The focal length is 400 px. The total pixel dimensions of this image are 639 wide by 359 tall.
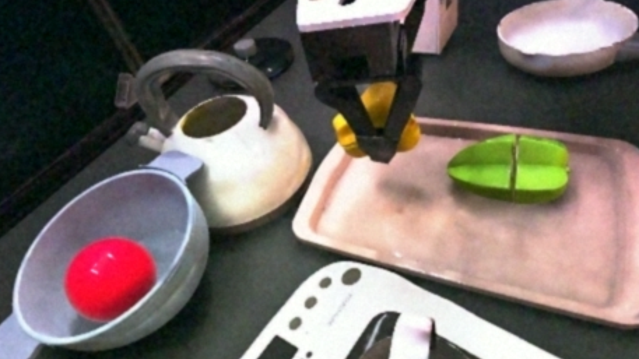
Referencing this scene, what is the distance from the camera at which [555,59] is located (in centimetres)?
34.4

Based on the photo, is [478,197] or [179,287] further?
[478,197]

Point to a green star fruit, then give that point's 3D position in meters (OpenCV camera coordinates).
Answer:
[548, 172], at (0.144, -0.004, 0.250)

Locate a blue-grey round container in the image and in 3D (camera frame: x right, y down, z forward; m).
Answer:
(141, 214), at (-0.136, 0.027, 0.313)

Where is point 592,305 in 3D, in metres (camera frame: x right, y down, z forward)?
(0.143, 0.066, 0.208)

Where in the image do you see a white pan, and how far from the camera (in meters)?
[529, 44], 0.411 meters

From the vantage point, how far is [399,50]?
177 mm

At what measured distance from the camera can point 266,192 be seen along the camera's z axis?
30.0 cm

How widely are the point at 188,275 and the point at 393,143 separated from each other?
14.5cm

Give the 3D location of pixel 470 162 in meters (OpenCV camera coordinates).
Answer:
(0.105, -0.012, 0.276)

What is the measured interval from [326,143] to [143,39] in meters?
0.28

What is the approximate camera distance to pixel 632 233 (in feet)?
0.76

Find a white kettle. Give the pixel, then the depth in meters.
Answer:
(243,185), 0.293 meters

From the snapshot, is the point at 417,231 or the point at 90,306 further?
the point at 417,231

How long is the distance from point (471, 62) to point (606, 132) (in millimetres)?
153

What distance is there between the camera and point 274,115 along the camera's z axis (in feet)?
1.04

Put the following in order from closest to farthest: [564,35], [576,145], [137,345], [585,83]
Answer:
[137,345]
[576,145]
[585,83]
[564,35]

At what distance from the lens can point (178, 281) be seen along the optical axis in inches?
9.29

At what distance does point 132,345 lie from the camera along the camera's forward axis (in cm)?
26.7

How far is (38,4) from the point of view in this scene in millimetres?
389
